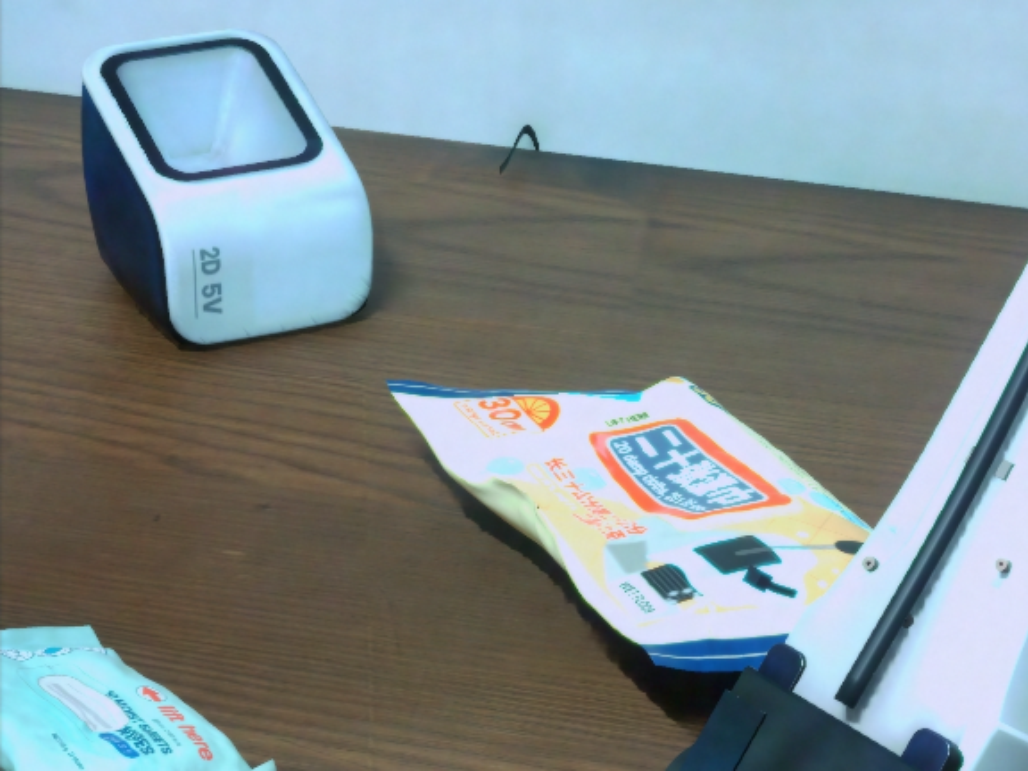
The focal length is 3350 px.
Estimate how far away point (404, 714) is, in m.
1.087
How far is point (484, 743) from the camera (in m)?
1.074
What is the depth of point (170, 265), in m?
1.307
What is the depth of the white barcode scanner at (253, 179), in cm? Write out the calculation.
Actual span ≈ 11.1 cm
Edges: (89, 207), (351, 163)
Span in pixels = √((351 − 89)² + (207 − 163)²) = 266 px
Depth = focal length × actual span ÷ span in pixels = 3350 × 11.1 ÷ 266 = 139.8 cm
